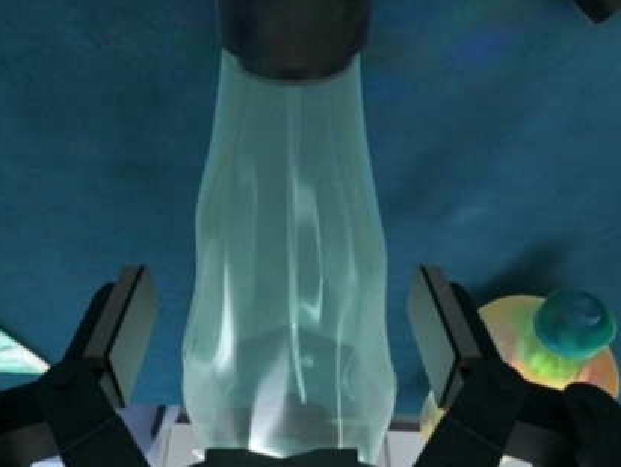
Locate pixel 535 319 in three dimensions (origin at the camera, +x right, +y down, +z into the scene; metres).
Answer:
(0.093, 0.035, 0.191)

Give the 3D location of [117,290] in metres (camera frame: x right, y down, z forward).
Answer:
(-0.056, 0.016, 0.124)

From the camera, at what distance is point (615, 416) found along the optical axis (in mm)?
100

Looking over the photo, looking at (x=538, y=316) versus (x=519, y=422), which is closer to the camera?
(x=519, y=422)

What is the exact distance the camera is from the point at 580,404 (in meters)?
0.102

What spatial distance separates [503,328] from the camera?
0.678 ft

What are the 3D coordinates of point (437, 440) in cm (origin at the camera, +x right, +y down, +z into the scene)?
(2.4, 4.0, 8.8)

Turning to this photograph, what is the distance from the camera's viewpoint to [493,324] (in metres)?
0.212

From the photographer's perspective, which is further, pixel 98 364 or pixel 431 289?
pixel 431 289

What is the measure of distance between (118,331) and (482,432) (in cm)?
8.8

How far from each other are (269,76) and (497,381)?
83 mm

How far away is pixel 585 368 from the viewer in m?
0.190

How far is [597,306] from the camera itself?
173 mm

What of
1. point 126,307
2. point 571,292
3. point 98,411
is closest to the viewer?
point 98,411

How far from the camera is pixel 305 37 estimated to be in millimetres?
74

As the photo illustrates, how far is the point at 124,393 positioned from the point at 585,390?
0.113 m

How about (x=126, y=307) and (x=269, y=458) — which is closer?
(x=269, y=458)

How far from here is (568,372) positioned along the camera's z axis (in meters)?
0.190

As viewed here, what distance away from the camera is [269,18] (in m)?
0.072

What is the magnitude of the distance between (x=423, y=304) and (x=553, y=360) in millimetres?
92

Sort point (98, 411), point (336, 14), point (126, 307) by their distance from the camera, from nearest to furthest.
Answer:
point (336, 14) < point (98, 411) < point (126, 307)

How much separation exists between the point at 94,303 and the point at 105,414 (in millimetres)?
42
